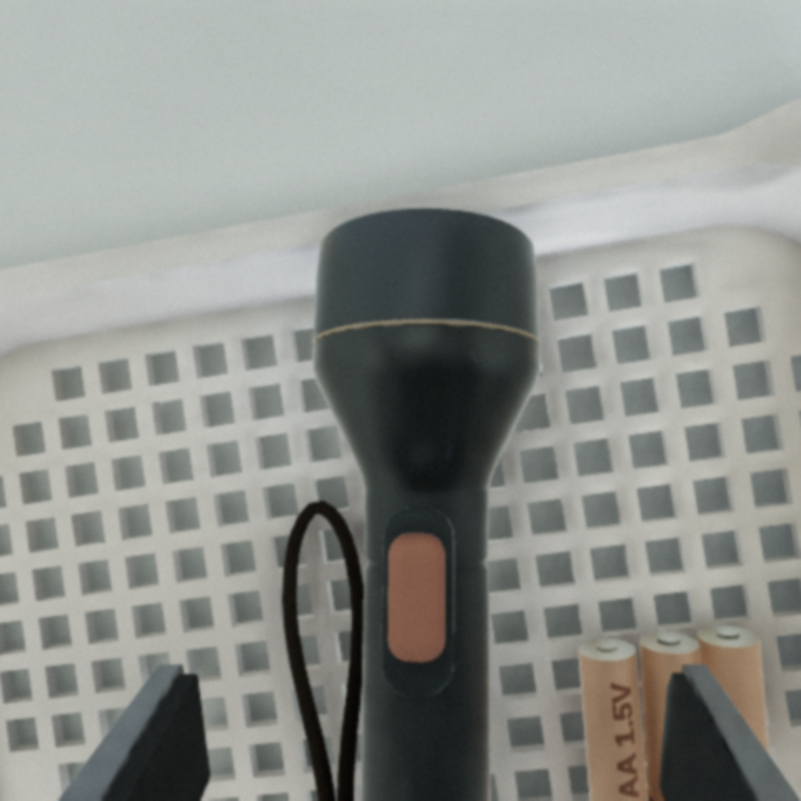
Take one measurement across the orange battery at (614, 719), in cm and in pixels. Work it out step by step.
Actual size ≈ 1.4 cm
Edge pixels: (584, 722), (640, 718)
Apparent size = √((640 − 584)² + (722 − 718)²) = 56 px
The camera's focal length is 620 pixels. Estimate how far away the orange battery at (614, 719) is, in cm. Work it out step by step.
Depth = focal length × actual size / apparent size = 620 × 1.4 / 56 = 15.5 cm
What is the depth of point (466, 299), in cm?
11.7
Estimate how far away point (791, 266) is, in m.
0.158
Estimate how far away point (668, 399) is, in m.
0.161
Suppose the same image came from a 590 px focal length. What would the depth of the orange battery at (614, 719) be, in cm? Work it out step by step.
Depth = focal length × actual size / apparent size = 590 × 1.4 / 56 = 14.8 cm
